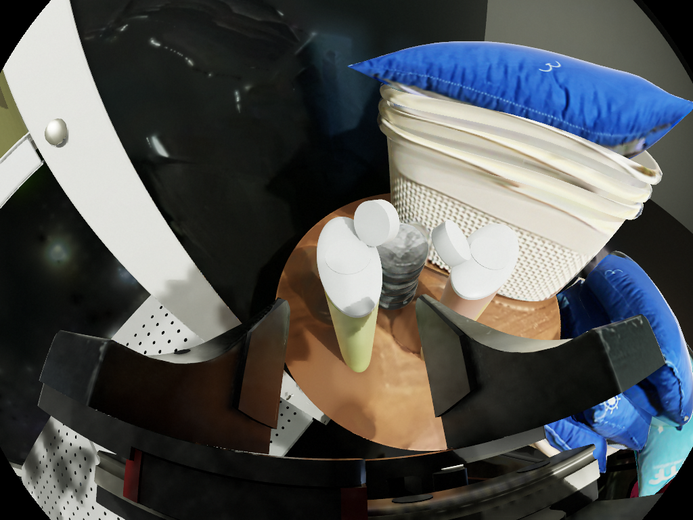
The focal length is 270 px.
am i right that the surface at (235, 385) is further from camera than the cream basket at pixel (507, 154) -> No.
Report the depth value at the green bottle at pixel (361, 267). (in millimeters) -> 214 millimeters.
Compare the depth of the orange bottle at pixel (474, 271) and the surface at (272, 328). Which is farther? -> The orange bottle at pixel (474, 271).
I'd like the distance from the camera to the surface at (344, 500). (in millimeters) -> 20 millimeters.
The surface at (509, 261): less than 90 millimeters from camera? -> No.
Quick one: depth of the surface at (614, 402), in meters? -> 0.219 meters.
